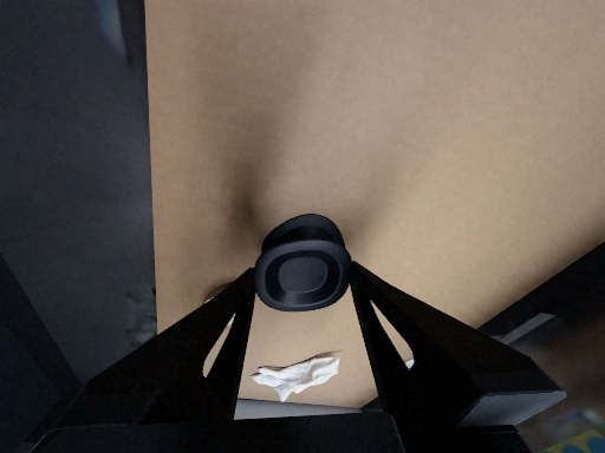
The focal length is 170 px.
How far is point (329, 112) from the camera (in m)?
0.090
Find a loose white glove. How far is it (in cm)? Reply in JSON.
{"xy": [320, 371], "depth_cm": 21.0}
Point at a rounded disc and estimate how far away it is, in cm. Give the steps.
Location: (296, 261)
Opposite edges: (254, 274), (350, 274)
Apparent span = 350 − 254 = 96 px
Actual span ≈ 6.0 cm
Depth = focal length × actual span / apparent span = 170 × 6.0 / 96 = 10.6 cm
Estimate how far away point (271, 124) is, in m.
0.091
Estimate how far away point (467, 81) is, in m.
0.086
